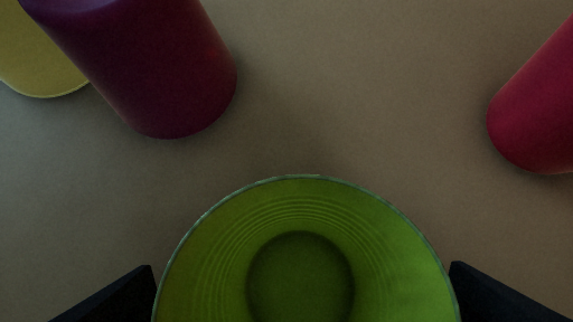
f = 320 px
How far does point (475, 65) lie from the point of view of this shot? Give it in meters. -> 0.190
Quick one: point (346, 281) nearer the lens than point (73, 157)? -> Yes
What depth would a depth sensor at the camera report for point (360, 30)? Give it in meters. -> 0.198
Let me know the depth of point (497, 63). Give it in meters. -> 0.190
Does point (402, 141) sit beyond the 0.24 m mark from the camera? -> No
Give the 3D distance separating point (402, 141) and point (491, 104). Give it in meters. -> 0.052
distance from camera to point (491, 104)? Give it in meters. -> 0.174
